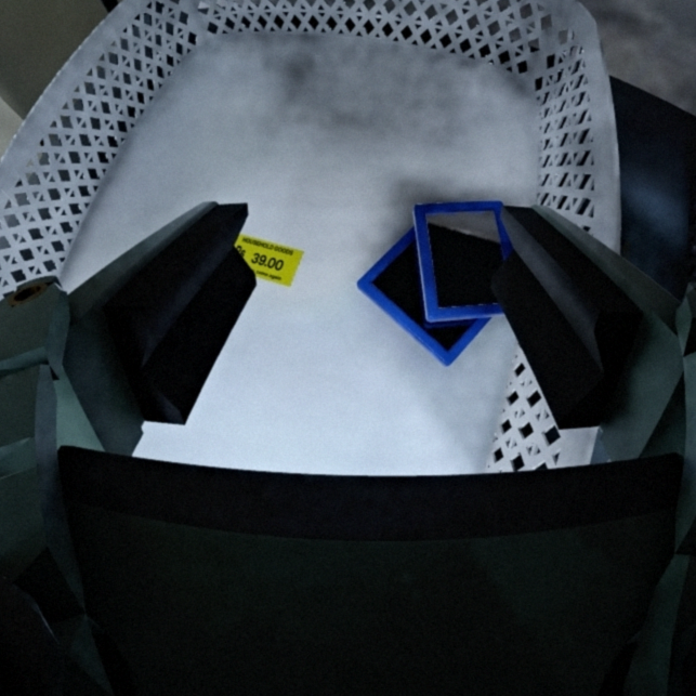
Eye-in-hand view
distance camera the small blue mirror at pixel (394, 272)
(in centimeters) Use a full sentence.
Answer:
The small blue mirror at pixel (394, 272) sits 17.6 cm from the camera.
Please give distance of the small blue mirror at pixel (394, 272) from the white basket at pixel (352, 117). (in centimeters) Use a full sentence.
Answer:
In the real scene, the small blue mirror at pixel (394, 272) and the white basket at pixel (352, 117) are separated by 9.5 cm, point to point.
For this image, determine the depth of the white basket at pixel (352, 117). (in centimeters) Use a full sentence.
Answer:
Measured from the camera, the white basket at pixel (352, 117) is 20.0 cm away.
Pixel (362, 585) — depth (centimeters)? Use a full sentence.
Answer:
The estimated depth of pixel (362, 585) from the camera is 2.1 cm.
Is pixel (378, 43) nearer than 38 cm to the camera or not?
Answer:
yes
What depth does the camera see pixel (240, 99) at (centimeters)? Use a full sentence.
Answer:
The photo places pixel (240, 99) at a depth of 21.0 cm.
